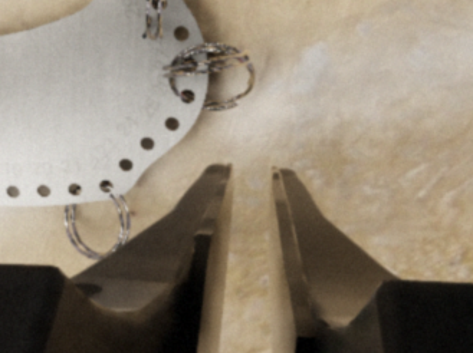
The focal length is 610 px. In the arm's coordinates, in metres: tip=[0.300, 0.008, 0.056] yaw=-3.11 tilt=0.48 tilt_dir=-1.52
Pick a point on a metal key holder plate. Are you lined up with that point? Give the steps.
Metal key holder plate: at (68, 95)
Where the gripper would land: (255, 95)
Error right in the image ≈ -0.051 m
Error up in the image ≈ 0.001 m
Image right, in the arm's axes = (cos(yaw), sin(yaw)) = (cos(-3.11), sin(-3.11)) = (-1.000, -0.032)
Image up, in the arm's axes = (-sin(yaw), cos(yaw)) = (0.032, -1.000)
Move = error right × image right + error up × image up = -0.051 × (-1.000, -0.032) + 0.001 × (0.032, -1.000) = (0.051, 0.001) m
Goal = tip + move = (0.300, 0.008) + (0.051, 0.001) = (0.351, 0.009) m
Distance to move = √(0.051² + 0.001²) = 0.051 m
Lined up (within 0.02 m)? 0.051 ≥ 0.02, so no
